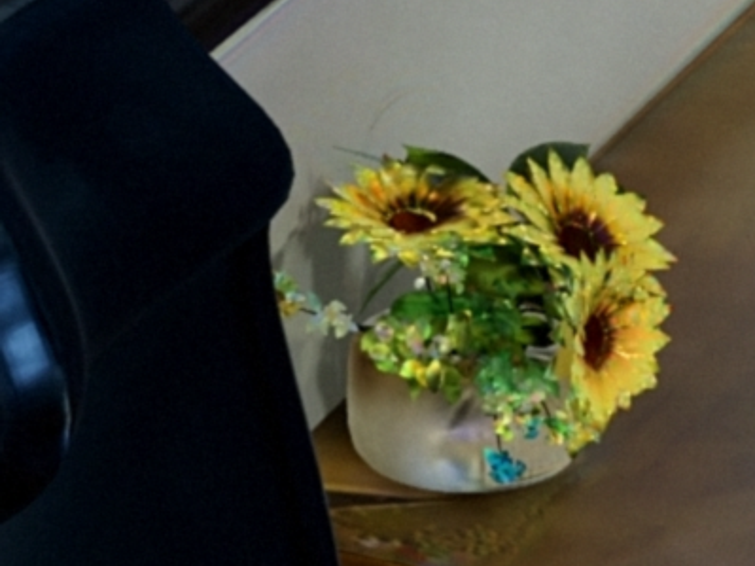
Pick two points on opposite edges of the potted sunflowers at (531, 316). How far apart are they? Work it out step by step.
Physical span ≈ 19.4 cm
Endpoints: (310, 319), (665, 315)
Span in pixels = sqrt((665 - 310)^2 + (319 - 315)^2) = 355 px
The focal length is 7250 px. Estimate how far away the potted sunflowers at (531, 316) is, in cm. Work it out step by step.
Distance = focal length * physical span / span in pixels = 7250 * 19.4 / 355 = 396.2 cm
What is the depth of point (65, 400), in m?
3.237
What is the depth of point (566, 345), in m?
3.832
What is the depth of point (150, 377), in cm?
358.3
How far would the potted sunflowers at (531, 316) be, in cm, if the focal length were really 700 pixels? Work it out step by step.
Distance = focal length * physical span / span in pixels = 700 * 19.4 / 355 = 38.3 cm
